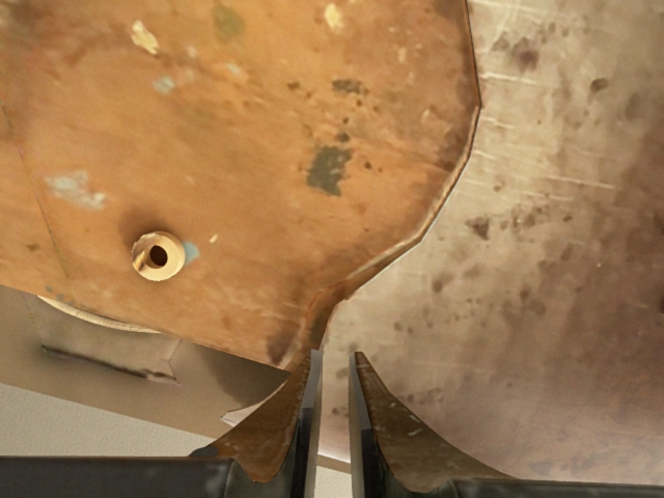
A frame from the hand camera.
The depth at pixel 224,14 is 225 mm.
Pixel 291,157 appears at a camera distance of 239 mm.
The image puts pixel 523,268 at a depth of 253 mm.
